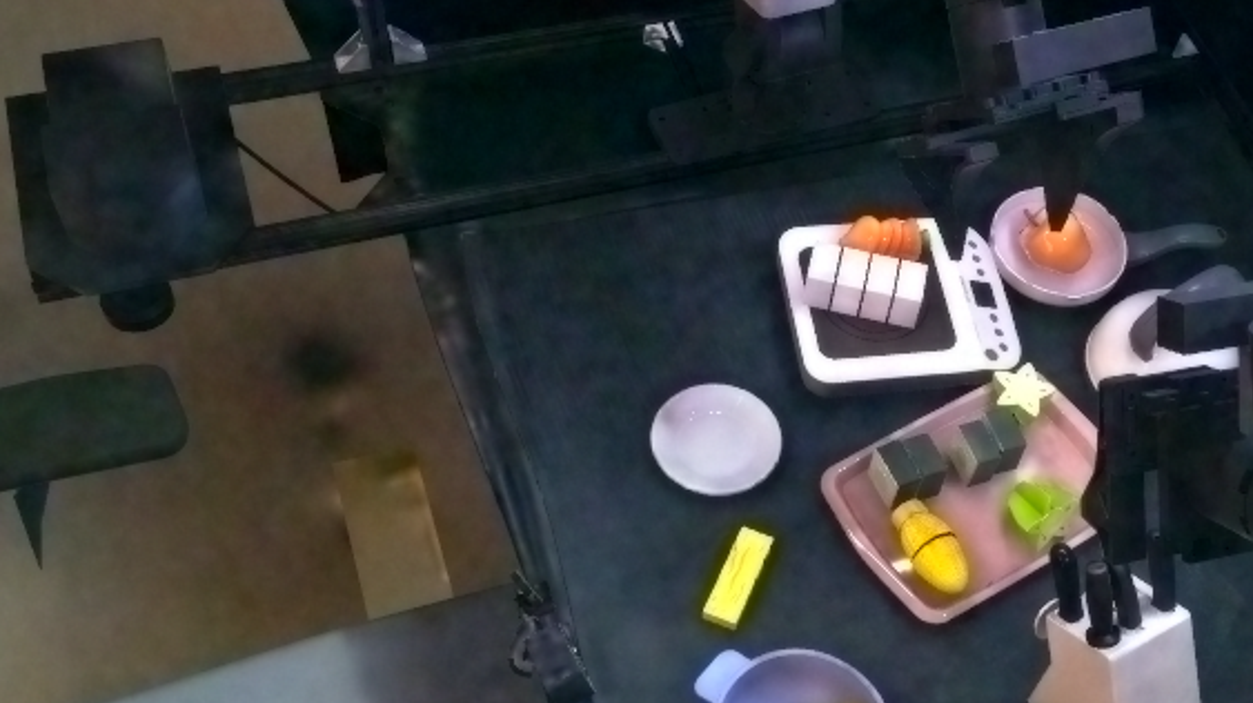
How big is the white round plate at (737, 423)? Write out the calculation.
True span ≈ 10.0 cm
Opposite edges: (649, 440), (781, 440)
Apparent span = 781 − 649 = 132 px
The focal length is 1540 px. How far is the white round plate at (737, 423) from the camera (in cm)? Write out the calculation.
Distance = focal length × true span ÷ apparent span = 1540 × 10.0 ÷ 132 = 116.7 cm
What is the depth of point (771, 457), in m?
1.167
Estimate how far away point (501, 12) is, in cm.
134.9
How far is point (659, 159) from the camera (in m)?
1.312
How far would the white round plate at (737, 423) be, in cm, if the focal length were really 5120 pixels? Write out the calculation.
Distance = focal length × true span ÷ apparent span = 5120 × 10.0 ÷ 132 = 387.9 cm
